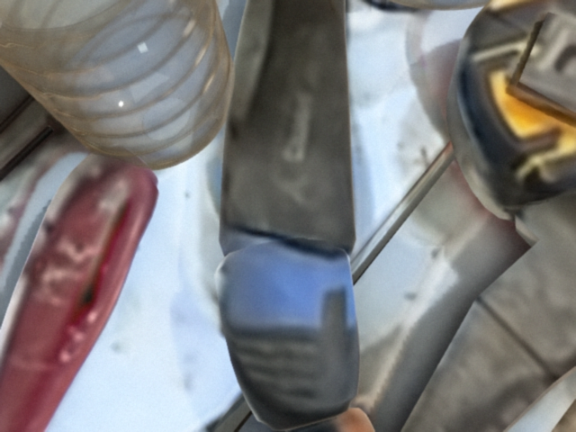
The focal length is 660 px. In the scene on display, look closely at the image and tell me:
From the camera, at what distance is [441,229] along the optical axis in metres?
0.22

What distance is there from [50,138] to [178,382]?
0.10m

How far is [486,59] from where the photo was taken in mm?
198

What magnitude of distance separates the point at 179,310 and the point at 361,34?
120 mm

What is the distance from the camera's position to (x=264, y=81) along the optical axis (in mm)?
210

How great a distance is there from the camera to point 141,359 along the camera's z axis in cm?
21.1

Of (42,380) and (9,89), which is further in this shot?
(9,89)

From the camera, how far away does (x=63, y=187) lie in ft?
0.69

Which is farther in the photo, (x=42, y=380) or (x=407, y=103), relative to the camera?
(x=407, y=103)

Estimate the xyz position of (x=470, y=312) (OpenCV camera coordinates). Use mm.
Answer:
(52, 28, 188)

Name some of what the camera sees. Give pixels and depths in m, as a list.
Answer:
- grey utility knife (266, 219): 0.191 m

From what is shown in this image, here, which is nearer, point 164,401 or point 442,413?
point 442,413

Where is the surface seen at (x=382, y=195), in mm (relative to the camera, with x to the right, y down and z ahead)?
(32, -7, 220)

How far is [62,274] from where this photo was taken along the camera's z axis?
0.20 m

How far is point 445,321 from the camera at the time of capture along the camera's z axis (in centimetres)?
20.9

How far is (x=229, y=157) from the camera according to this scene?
20.5 centimetres

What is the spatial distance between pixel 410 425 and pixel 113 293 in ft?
0.32

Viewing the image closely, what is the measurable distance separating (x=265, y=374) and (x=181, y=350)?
44 mm
